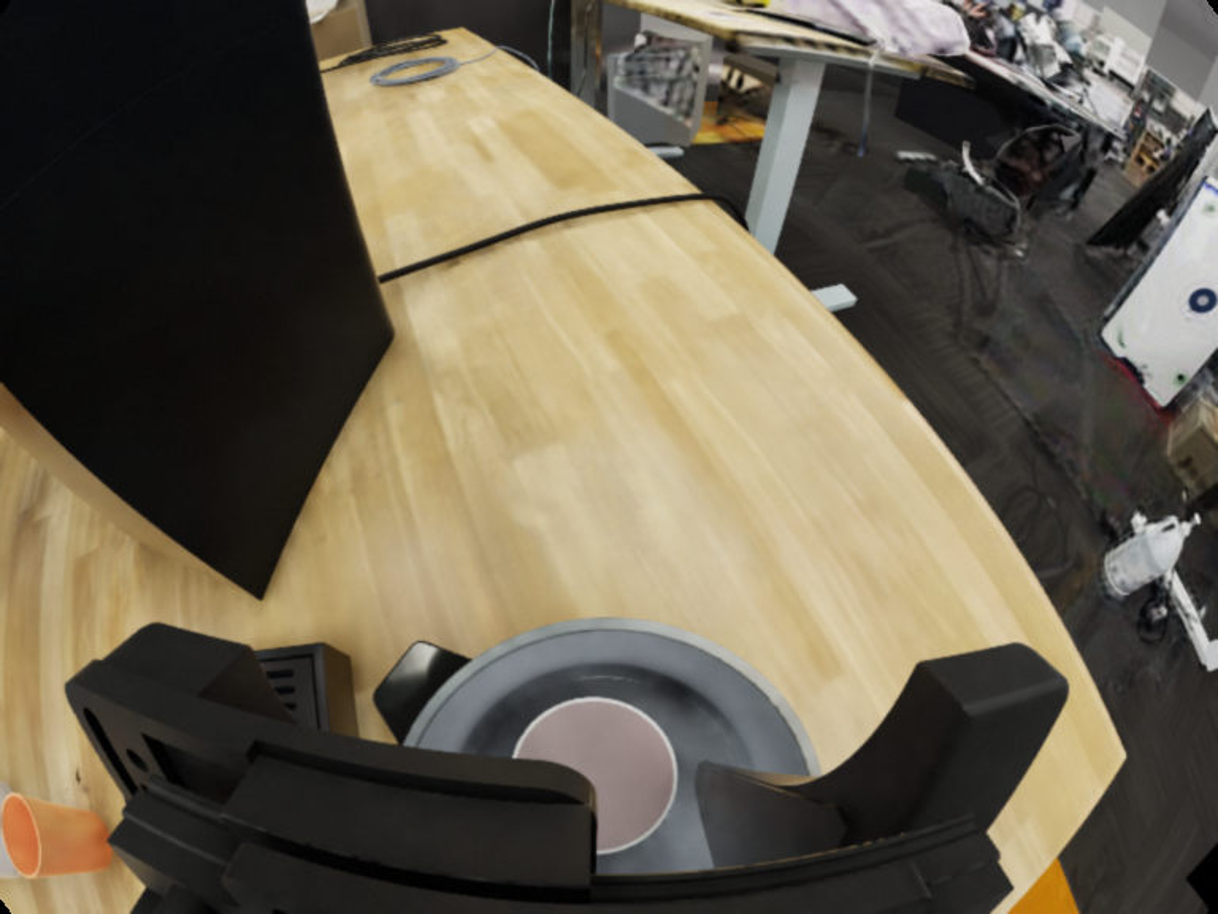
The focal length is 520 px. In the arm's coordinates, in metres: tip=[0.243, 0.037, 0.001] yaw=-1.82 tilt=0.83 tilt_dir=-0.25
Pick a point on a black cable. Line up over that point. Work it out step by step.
Black cable: pixel (735, 207)
Where the gripper would land: (586, 770)
Error right in the picture ≈ 0.114 m
Error up in the picture ≈ 0.401 m
Picture right, in the arm's axes = (cos(yaw), sin(yaw)) = (cos(-1.82), sin(-1.82)) = (-0.247, -0.969)
Picture up, in the arm's axes = (-sin(yaw), cos(yaw)) = (0.969, -0.247)
Move = error right × picture right + error up × picture up = 0.114 × (-0.247, -0.969) + 0.401 × (0.969, -0.247) = (0.360, -0.210) m
New position = tip + move = (0.243, 0.037) + (0.360, -0.210) = (0.603, -0.173) m
Distance to move = √(0.360² + (-0.210)²) = 0.417 m
Lined up before the move (within 0.02 m)? 0.417 ≥ 0.02, so no
